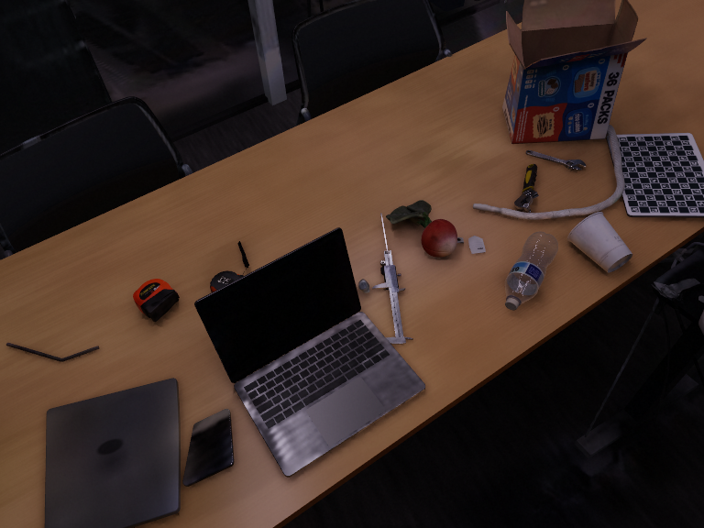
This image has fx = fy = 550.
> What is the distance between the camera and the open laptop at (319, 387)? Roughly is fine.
About 1.04 m
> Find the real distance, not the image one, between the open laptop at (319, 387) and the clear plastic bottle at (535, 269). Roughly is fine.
About 0.50 m
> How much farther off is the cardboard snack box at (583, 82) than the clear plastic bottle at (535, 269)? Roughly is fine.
About 0.22 m
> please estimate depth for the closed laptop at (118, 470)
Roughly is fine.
About 0.95 m
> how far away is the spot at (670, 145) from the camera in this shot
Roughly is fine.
About 1.45 m
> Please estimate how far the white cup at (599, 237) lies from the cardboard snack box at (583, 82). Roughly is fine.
About 0.42 m
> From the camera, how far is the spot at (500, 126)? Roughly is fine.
About 1.55 m
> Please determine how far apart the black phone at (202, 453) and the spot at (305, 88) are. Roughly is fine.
About 1.09 m
